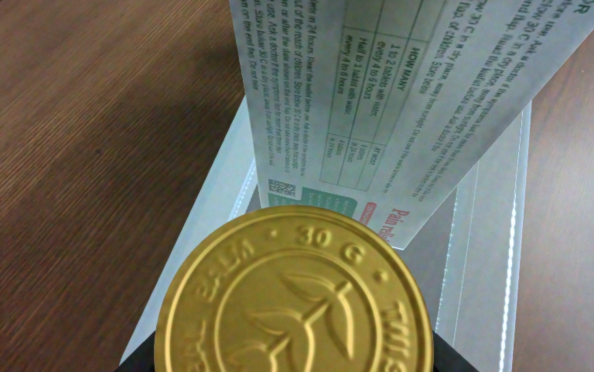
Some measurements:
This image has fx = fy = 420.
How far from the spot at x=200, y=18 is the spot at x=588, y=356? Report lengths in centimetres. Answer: Around 33.7 cm
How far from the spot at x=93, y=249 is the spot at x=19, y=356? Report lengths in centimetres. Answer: Around 6.3 cm
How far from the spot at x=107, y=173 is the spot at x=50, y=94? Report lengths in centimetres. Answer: Around 8.0 cm
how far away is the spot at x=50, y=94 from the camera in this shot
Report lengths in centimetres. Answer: Around 29.4 cm
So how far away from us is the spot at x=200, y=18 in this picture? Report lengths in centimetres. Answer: Around 33.1 cm
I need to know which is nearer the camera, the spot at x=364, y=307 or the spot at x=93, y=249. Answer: The spot at x=364, y=307
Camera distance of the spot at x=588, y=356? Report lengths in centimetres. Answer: Around 22.6 cm
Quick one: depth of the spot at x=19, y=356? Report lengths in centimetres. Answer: Around 21.8 cm
